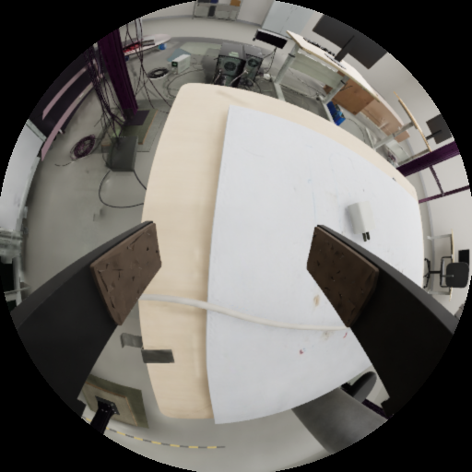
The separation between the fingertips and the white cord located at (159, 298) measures 12.4 centimeters.
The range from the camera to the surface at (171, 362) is 15.5 centimeters.
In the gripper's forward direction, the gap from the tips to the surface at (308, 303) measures 7.4 centimeters.
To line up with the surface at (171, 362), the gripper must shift left.
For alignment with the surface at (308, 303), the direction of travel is right.
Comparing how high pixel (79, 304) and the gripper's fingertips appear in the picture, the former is lower.
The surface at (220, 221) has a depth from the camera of 17.5 centimeters.
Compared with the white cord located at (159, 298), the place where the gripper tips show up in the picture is higher.
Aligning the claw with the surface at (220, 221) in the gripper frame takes 1.4 centimeters left and 1.2 centimeters down.
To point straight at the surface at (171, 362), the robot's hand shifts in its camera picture down.
